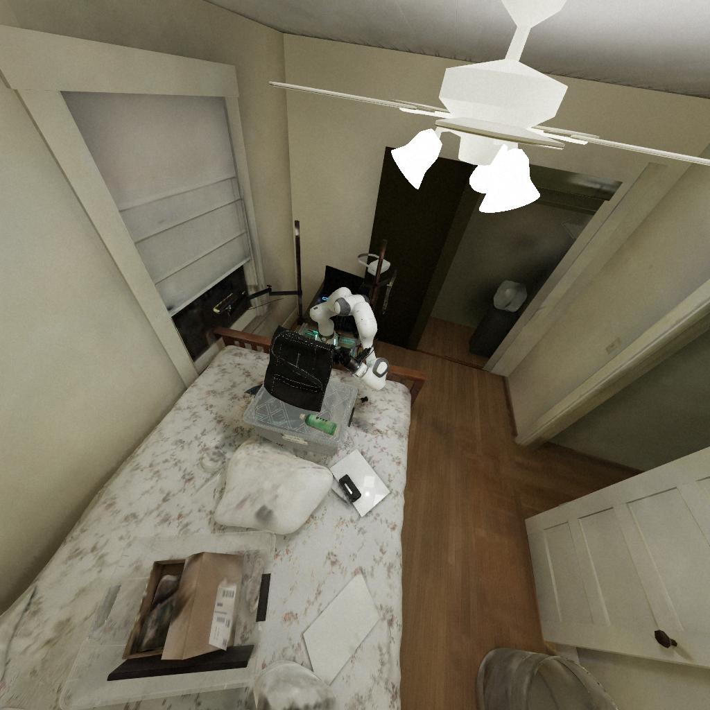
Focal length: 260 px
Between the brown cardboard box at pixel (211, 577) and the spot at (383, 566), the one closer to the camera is the brown cardboard box at pixel (211, 577).
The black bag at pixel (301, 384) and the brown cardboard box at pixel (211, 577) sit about 0.82 m from each other.
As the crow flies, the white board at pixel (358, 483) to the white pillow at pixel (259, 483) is 0.53 m.
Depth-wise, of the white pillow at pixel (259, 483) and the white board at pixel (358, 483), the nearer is the white pillow.
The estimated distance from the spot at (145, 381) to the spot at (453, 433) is 2.57 m.
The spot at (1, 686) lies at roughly 0.85 m from the camera.
